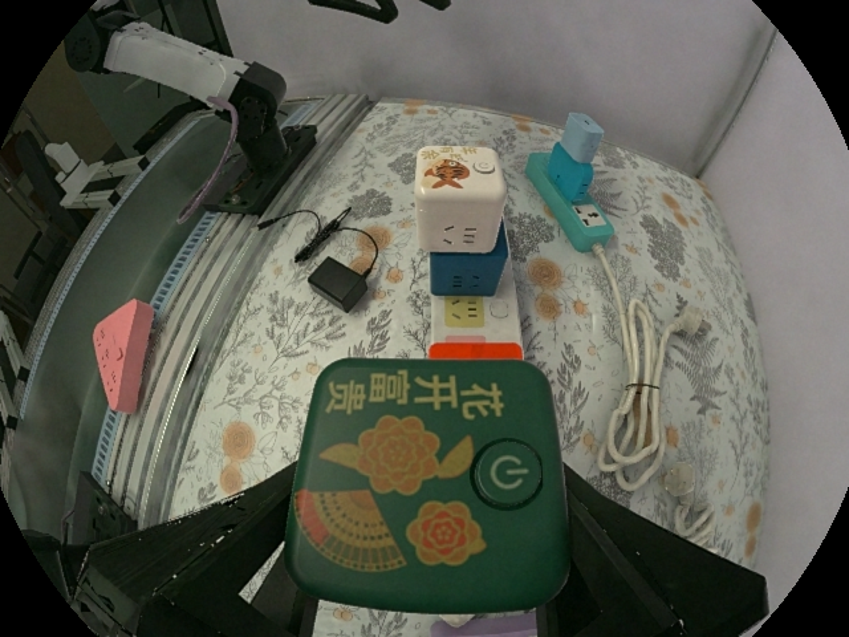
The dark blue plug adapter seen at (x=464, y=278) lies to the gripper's right.
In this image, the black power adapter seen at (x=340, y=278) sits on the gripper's left.
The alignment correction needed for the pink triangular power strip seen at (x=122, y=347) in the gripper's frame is 14.2 inches to the left and 1.6 inches down.
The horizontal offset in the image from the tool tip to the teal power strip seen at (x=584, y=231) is 6.2 inches to the right.
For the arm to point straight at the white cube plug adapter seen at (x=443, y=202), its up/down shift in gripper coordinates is 3.0 inches up.
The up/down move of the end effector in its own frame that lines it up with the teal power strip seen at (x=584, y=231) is 2.2 inches up.
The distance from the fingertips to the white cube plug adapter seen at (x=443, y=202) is 5.7 inches.
